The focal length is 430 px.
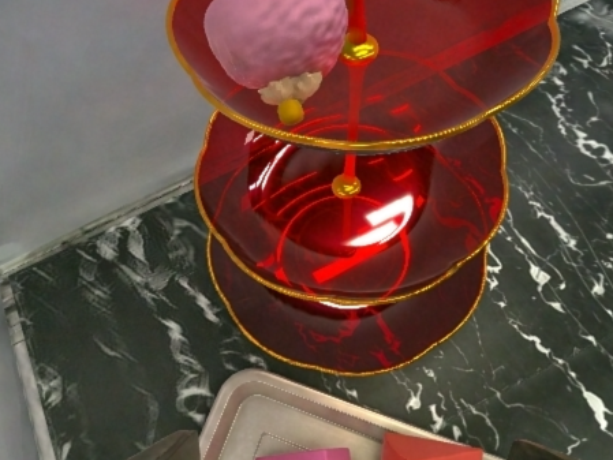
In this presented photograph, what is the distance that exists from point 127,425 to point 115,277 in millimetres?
132

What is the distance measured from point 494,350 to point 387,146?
27.7 centimetres

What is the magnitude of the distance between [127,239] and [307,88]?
310 mm

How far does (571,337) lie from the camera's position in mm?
352

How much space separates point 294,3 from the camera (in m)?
0.151

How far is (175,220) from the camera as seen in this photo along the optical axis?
426 millimetres

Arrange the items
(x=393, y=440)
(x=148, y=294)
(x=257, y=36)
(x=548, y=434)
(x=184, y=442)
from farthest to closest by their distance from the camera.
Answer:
(x=148, y=294), (x=548, y=434), (x=393, y=440), (x=257, y=36), (x=184, y=442)

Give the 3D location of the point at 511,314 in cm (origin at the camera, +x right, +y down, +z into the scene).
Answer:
(17.4, 7.3, 36.4)

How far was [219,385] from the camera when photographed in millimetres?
349

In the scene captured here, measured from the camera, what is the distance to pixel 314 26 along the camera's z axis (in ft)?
0.509

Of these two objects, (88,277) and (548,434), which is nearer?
(548,434)

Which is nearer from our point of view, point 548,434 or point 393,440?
point 393,440

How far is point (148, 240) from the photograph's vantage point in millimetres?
417

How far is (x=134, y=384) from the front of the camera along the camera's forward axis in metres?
0.353

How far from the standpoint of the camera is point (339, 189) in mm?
297

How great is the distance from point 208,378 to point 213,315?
5.4 centimetres

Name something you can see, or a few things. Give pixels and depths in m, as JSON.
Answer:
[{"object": "pink round cake", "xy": [280, 58], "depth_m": 0.159}]

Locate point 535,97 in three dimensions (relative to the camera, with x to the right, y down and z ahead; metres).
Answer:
(0.251, -0.145, 0.475)
